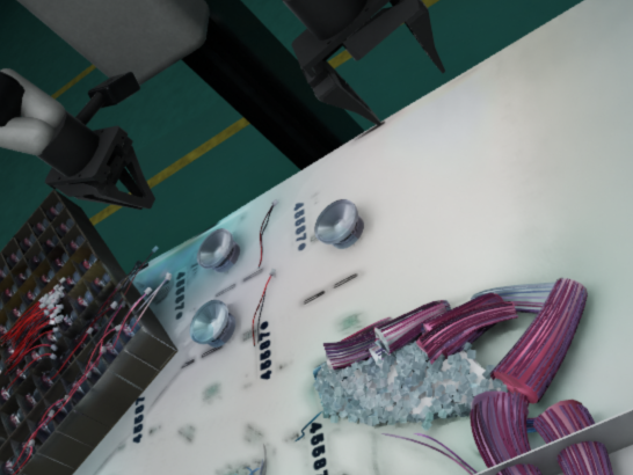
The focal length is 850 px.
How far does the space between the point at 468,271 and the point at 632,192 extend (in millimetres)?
160

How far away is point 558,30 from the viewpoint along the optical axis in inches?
35.27

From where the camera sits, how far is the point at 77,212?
1285 millimetres

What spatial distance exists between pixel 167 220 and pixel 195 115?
435mm

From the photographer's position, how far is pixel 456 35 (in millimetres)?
2204

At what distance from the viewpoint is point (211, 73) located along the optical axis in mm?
1377

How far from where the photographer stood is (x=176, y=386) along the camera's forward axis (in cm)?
97.3

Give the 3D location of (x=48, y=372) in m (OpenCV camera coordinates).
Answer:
(-0.333, 0.168, 1.045)

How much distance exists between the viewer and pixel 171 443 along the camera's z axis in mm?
928

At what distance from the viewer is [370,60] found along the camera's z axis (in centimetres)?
237.9

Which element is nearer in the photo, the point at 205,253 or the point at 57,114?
the point at 57,114

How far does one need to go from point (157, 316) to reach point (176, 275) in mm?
60

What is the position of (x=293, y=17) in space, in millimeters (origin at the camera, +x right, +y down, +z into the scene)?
(-74, -718, 2771)

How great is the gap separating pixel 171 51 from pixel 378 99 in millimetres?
1144

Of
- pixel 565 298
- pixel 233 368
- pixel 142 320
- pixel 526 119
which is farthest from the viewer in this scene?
pixel 142 320

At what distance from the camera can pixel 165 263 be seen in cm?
112.1

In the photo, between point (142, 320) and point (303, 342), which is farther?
point (142, 320)

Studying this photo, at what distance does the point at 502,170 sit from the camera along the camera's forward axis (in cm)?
84.0

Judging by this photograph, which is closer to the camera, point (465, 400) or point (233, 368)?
point (465, 400)

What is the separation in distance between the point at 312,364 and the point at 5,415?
0.45m

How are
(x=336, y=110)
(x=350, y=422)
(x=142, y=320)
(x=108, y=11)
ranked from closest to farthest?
(x=350, y=422)
(x=142, y=320)
(x=108, y=11)
(x=336, y=110)

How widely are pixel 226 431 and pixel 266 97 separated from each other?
697 mm

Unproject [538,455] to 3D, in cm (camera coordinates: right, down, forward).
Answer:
(16.0, 15.8, 61.5)
